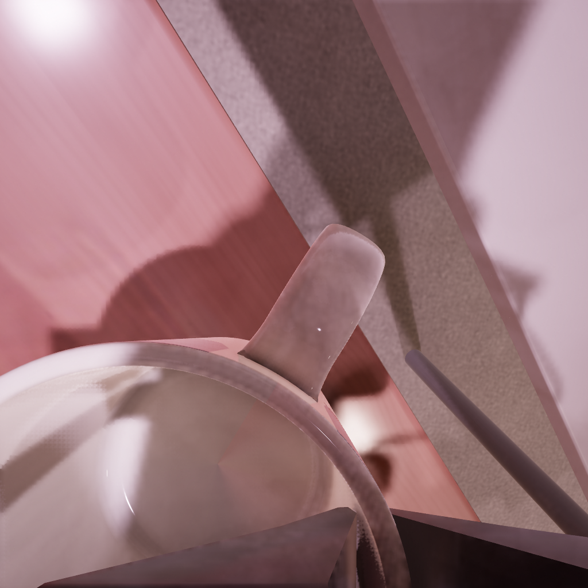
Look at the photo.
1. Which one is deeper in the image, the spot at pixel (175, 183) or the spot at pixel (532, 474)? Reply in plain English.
Checking the spot at pixel (532, 474) against the spot at pixel (175, 183), the farther from the camera turns out to be the spot at pixel (532, 474).
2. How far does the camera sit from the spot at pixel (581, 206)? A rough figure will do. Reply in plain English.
The distance between the lens and the spot at pixel (581, 206) is 22 cm.
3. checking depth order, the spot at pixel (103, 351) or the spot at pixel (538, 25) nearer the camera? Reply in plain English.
For the spot at pixel (103, 351) versus the spot at pixel (538, 25), closer to the camera is the spot at pixel (103, 351).
